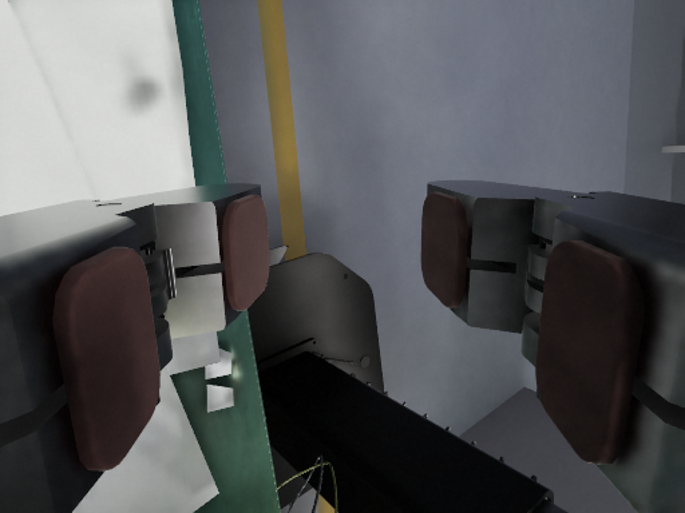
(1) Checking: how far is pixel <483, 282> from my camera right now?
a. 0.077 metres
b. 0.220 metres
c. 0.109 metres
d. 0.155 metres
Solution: c.
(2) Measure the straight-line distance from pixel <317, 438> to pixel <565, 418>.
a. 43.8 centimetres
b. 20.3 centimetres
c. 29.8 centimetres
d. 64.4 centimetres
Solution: d.
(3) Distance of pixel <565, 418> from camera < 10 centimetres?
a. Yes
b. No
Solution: a.
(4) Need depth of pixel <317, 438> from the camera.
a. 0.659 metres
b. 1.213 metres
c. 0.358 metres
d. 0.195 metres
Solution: a.
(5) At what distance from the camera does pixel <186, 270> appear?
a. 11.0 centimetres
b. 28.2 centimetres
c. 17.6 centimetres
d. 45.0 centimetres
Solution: a.
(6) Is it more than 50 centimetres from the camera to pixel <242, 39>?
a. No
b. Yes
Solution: b.
